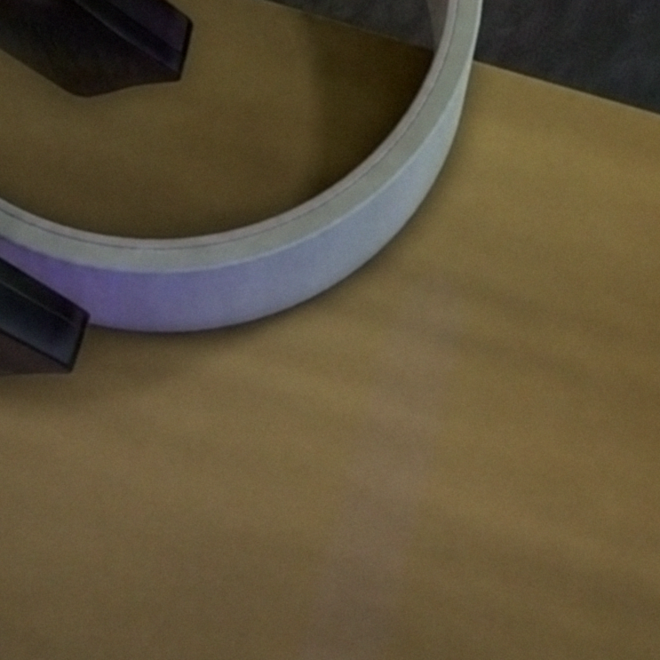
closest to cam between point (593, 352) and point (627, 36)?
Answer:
point (593, 352)
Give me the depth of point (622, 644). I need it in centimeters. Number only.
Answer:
26.0
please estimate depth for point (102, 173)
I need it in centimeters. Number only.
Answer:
27.8
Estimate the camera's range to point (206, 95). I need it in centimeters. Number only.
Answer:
28.2
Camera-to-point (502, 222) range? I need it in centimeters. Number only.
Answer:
27.7
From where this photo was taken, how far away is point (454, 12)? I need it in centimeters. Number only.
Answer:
25.9
